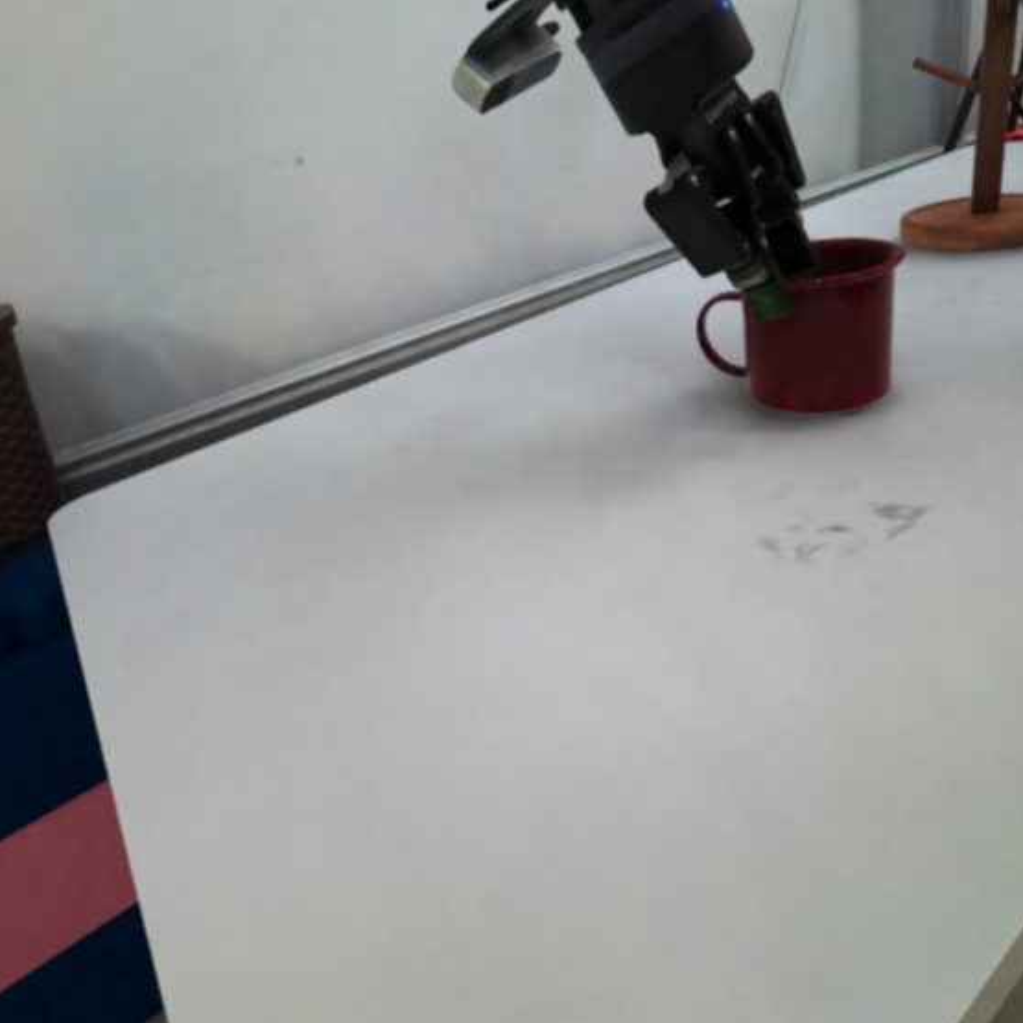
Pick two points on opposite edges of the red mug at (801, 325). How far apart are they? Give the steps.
Real size ≈ 12.3 cm
Edges: (697, 325), (893, 325)
Apparent size = 893 - 697 = 196 px
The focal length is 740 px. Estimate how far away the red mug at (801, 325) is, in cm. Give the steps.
Depth = focal length * real size / apparent size = 740 * 12.3 / 196 = 46.4 cm
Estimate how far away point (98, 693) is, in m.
0.357
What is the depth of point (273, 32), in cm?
78.8
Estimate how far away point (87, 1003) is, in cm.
69.4
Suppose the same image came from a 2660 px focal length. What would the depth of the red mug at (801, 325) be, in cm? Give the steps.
Depth = focal length * real size / apparent size = 2660 * 12.3 / 196 = 166.9 cm
